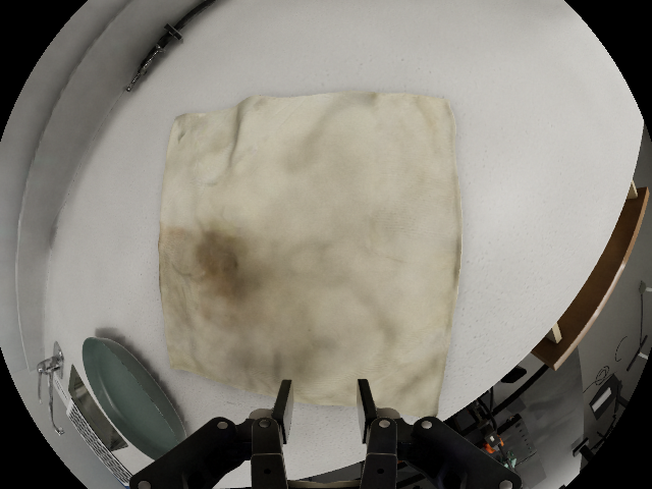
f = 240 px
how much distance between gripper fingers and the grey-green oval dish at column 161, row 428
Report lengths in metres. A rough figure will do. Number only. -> 0.34
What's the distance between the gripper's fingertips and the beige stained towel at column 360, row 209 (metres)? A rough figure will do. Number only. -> 0.13
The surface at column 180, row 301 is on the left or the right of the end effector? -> left
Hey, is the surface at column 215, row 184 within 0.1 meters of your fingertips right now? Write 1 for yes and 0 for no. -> 0
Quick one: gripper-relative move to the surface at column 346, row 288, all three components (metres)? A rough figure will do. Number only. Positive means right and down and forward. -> 0.02, -0.06, 0.05
